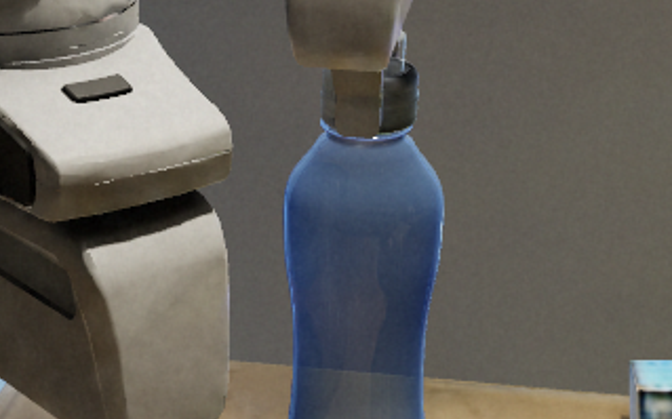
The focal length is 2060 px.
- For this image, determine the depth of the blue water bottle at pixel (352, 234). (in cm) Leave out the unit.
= 83.8
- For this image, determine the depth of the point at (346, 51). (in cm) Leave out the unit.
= 74.1
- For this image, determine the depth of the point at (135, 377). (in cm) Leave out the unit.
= 59.8
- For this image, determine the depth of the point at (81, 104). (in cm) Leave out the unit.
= 60.0
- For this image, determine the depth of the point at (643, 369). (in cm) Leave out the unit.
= 124.2
